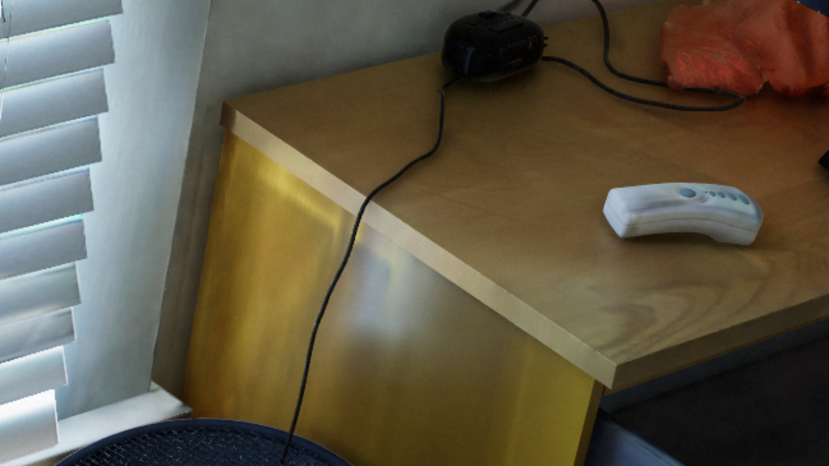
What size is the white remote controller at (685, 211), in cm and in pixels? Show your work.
Actual size ≈ 13.0 cm
Edges: (604, 206), (762, 216)
Size in the image = √((762 - 604)² + (216 - 206)²) = 158 px
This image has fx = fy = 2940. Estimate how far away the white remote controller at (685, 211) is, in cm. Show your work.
Distance = focal length · actual size / size in the image = 2940 · 13.0 / 158 = 241.9 cm
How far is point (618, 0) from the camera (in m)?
2.870
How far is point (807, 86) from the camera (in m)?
2.695
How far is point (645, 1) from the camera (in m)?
2.901
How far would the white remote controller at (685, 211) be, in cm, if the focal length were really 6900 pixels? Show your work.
Distance = focal length · actual size / size in the image = 6900 · 13.0 / 158 = 567.7 cm
